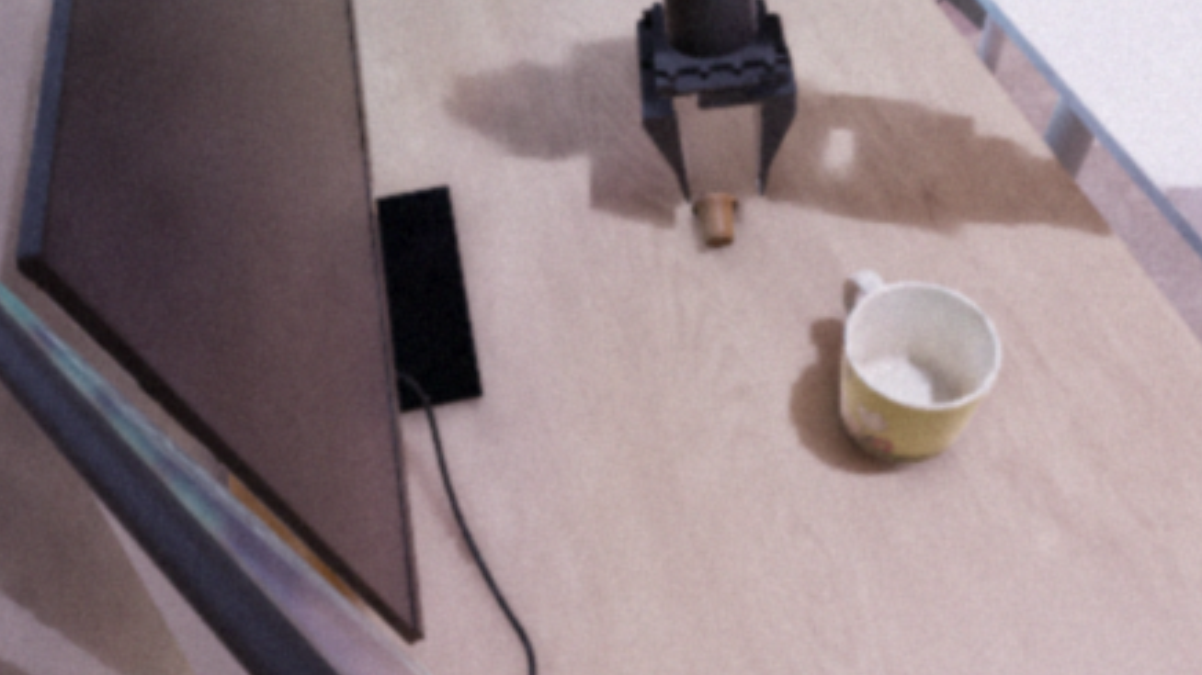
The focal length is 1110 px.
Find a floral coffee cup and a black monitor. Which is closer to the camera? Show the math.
Floral coffee cup: pixel (902, 409), depth ≈ 59.2 cm
Black monitor: pixel (158, 17), depth ≈ 38.7 cm
Compare the depths: 38.7 < 59.2
Closer: black monitor
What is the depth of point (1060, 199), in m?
0.749
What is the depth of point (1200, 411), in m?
0.649
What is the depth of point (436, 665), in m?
0.614
